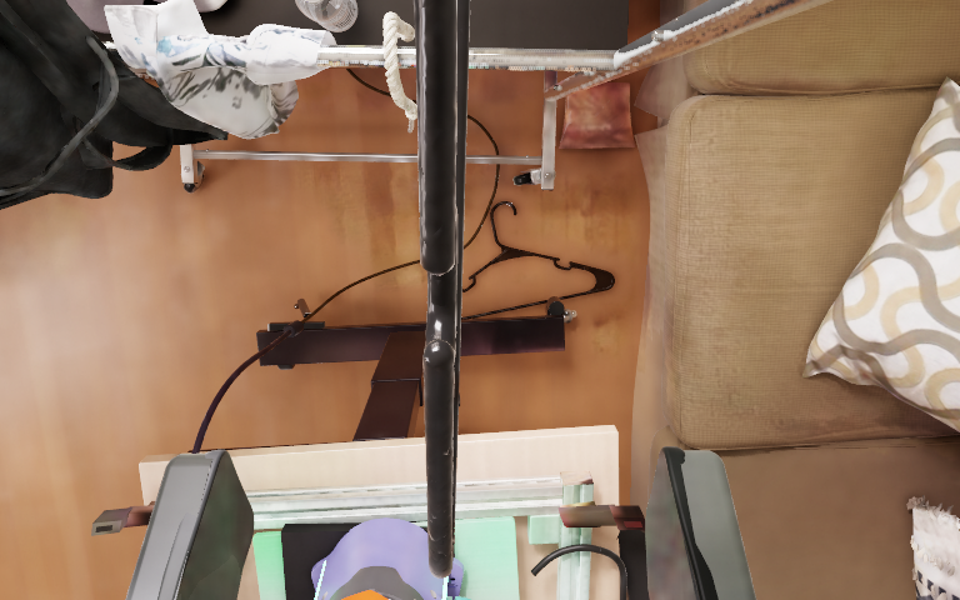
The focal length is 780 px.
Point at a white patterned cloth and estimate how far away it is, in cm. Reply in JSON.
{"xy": [250, 103], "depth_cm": 97.6}
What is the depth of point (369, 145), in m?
1.623
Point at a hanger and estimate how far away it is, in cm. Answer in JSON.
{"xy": [601, 281], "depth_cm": 168.4}
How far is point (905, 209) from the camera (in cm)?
111.2
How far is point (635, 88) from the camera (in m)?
1.600
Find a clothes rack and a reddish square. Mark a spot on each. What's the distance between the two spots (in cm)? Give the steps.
Clothes rack: at (690, 33), depth ≈ 48.8 cm
Reddish square: at (600, 113), depth ≈ 156.7 cm
Difference across the image ≈ 23.6 cm
Depth difference = 156.7 - 48.8 = 107.9 cm
Total distance = sqrt(difference across the image^2 + depth difference^2) = sqrt(23.6^2 + 107.9^2) = 110.5 cm
